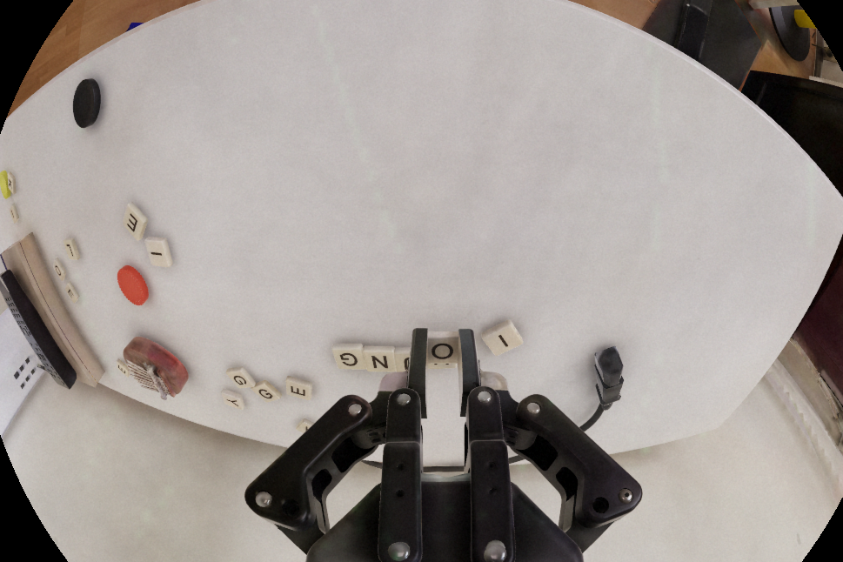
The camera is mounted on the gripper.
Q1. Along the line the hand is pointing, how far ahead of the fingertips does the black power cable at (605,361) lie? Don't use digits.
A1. One centimetre.

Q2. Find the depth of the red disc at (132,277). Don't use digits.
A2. Fifteen centimetres.

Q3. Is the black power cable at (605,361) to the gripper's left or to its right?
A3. Right.

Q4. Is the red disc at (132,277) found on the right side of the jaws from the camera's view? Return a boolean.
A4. False

